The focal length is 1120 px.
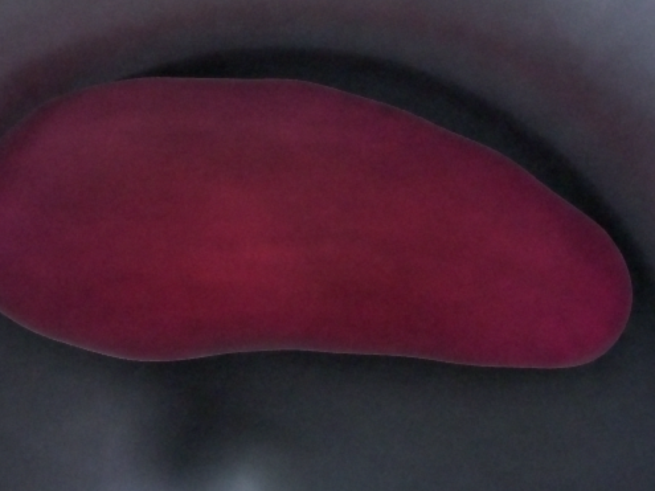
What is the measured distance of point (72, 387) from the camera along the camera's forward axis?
0.20 m

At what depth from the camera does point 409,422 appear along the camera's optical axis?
201 millimetres

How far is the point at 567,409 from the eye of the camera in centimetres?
20.2

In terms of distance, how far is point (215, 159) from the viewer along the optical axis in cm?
16.4

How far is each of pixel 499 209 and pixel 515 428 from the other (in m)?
0.05

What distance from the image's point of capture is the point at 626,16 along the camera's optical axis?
0.14 meters

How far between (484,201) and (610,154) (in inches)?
1.11

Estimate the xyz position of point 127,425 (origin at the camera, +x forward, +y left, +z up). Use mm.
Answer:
(200, 36, -32)

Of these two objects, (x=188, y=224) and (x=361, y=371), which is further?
(x=361, y=371)

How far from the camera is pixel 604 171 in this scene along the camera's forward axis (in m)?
0.19

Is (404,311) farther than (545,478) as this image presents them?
No

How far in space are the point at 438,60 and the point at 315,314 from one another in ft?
0.18

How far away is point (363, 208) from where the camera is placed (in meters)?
0.17

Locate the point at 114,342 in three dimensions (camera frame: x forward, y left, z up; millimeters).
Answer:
(170, 33, -15)

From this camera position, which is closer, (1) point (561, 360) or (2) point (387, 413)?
(1) point (561, 360)

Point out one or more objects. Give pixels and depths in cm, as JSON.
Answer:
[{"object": "purple red sweet potato", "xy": [78, 221], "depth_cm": 16.1}]

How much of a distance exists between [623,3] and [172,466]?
0.368 feet

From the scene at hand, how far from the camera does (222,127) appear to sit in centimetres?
16.7
